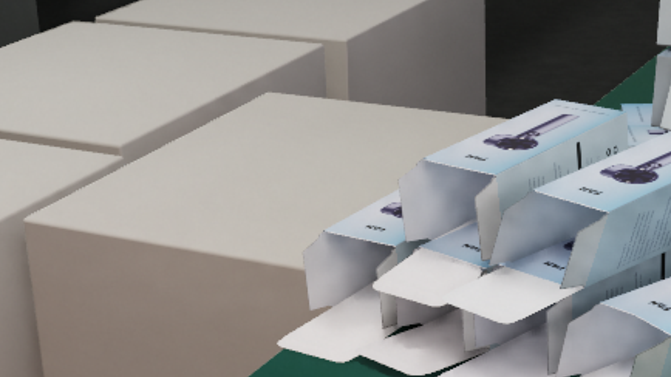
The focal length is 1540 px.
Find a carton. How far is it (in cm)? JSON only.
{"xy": [608, 204], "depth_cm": 91.7}
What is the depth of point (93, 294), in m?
1.666
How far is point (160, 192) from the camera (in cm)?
173.4
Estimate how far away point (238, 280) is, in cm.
155.8
